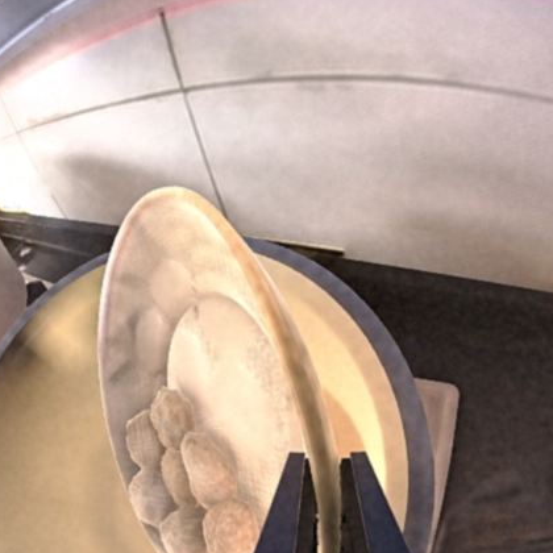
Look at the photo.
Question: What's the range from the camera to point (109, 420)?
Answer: 17.4 cm

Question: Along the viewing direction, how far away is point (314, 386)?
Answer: 6.3 cm

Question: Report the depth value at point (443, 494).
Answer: 19.9 cm

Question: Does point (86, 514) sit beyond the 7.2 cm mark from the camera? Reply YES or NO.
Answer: YES

